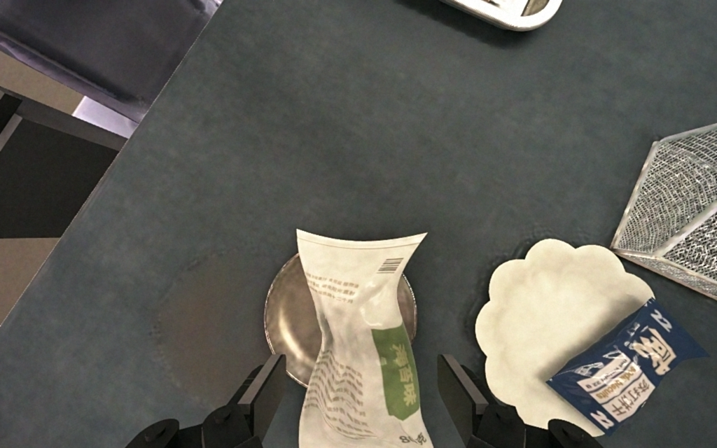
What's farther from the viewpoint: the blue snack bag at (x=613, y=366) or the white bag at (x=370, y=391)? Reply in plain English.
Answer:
From the camera's viewpoint, the farther of the blue snack bag at (x=613, y=366) and the white bag at (x=370, y=391) is the blue snack bag.
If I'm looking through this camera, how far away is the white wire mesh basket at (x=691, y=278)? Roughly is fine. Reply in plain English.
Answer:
Seen from the camera, the white wire mesh basket at (x=691, y=278) lies at a depth of 7in.
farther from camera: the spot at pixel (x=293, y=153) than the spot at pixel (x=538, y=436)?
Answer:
Yes
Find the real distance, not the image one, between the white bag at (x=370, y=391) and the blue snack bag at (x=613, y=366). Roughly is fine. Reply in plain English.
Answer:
Measured point to point, the white bag at (x=370, y=391) and the blue snack bag at (x=613, y=366) are 8in apart.
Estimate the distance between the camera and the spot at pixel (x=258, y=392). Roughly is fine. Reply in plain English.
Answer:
The spot at pixel (x=258, y=392) sits 4in from the camera.
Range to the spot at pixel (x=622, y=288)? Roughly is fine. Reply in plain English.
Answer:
From where the picture was taken, the spot at pixel (x=622, y=288) is about 8in away.
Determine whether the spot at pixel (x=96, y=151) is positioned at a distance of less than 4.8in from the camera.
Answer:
No
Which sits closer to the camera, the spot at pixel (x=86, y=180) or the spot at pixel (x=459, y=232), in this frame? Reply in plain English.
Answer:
The spot at pixel (x=86, y=180) and the spot at pixel (x=459, y=232) differ in depth, and the closer of them is the spot at pixel (x=459, y=232).
